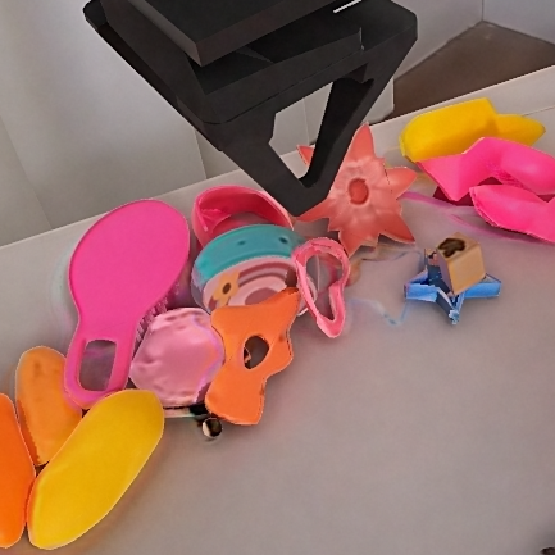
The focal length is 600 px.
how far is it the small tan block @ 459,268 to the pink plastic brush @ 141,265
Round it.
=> 6 in
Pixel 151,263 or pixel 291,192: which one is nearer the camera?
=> Pixel 291,192
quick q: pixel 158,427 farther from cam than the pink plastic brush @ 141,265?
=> No
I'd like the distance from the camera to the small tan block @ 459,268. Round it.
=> 11 in
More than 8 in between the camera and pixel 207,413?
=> Yes
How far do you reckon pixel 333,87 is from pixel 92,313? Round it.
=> 7 in
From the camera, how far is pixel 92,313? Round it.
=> 12 in
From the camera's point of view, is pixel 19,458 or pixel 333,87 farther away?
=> Pixel 19,458
